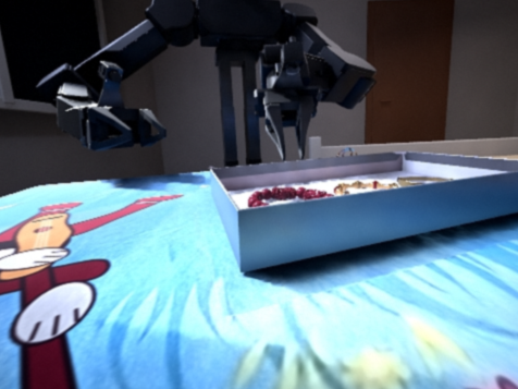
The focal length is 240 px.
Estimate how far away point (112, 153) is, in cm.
185.4
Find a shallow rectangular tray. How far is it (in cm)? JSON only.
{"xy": [490, 192], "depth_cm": 18.0}
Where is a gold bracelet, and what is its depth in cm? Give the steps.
Location: (358, 185)
Opposite edges: (334, 189), (396, 184)
Size in the image = sqrt((396 - 334)**2 + (189 - 184)**2) = 62 px
Real size ~ 7.0 cm
Distance = focal length * real size / size in the image = 240 * 7.0 / 62 = 27.1 cm
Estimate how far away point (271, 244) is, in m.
0.13
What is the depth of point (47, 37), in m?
1.30
